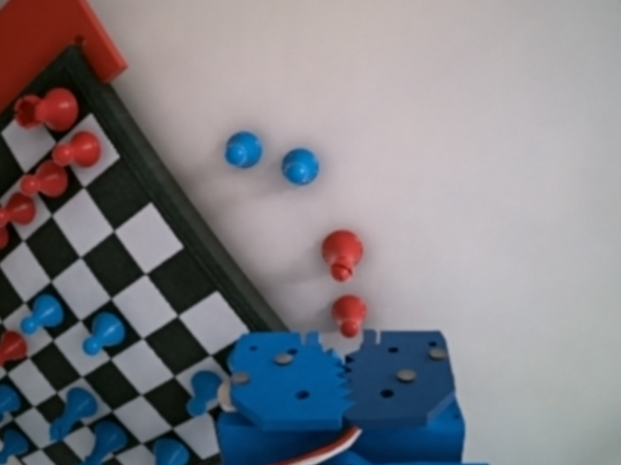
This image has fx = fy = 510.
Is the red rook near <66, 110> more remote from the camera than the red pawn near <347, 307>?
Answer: Nope
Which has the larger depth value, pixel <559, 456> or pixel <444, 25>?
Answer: Pixel <559, 456>
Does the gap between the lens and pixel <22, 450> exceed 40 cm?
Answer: Nope
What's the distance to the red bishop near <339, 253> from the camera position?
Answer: 19.4 cm
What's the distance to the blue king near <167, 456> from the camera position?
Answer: 21.5 cm
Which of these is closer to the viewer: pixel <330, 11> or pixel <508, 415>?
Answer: Pixel <330, 11>
